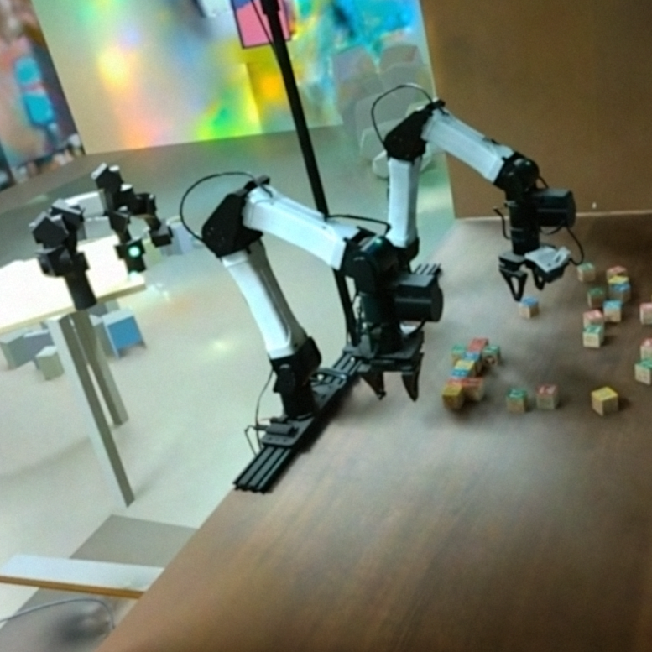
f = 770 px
> Find the depth of point (462, 554). Use m. Return JSON.
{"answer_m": 1.04}
> Is the camera closer to point (511, 97) than to point (440, 133)? Return JSON.
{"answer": false}
> Which is the more faraway one, point (604, 166) or point (267, 338)? Return JSON.
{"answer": "point (604, 166)"}
> What is the depth value of point (256, 617)? Use m. Return JSON.
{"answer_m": 1.01}
